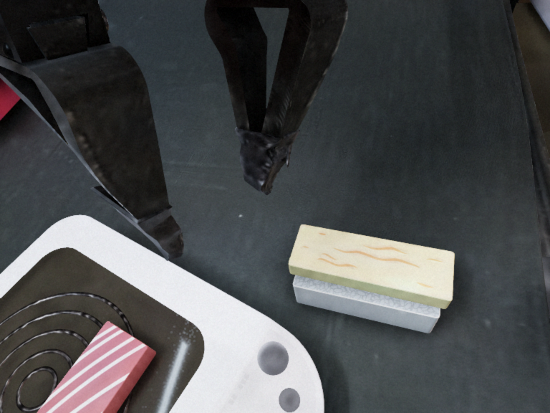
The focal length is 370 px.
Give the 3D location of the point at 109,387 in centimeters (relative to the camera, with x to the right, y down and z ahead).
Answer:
(-6.5, 7.1, 14.7)

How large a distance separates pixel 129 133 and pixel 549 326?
203 mm

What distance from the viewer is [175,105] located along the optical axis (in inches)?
12.98

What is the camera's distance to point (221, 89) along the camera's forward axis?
1.099 ft

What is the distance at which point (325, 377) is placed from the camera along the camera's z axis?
0.588ft

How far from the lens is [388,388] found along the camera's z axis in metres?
0.173

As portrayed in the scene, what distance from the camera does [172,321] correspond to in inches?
6.71

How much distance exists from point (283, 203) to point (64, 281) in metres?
0.134

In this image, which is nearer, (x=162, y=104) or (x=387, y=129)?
(x=387, y=129)

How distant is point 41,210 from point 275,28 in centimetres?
28.0

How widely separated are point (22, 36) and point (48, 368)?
150 mm

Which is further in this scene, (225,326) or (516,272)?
(516,272)

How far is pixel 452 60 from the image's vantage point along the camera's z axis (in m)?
0.314

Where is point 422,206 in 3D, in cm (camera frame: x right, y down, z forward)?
(9.1, 0.0, 23.0)

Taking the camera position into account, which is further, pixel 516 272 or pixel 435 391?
pixel 516 272

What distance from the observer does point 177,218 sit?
0.252 m

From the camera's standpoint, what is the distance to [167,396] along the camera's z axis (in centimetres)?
15.1
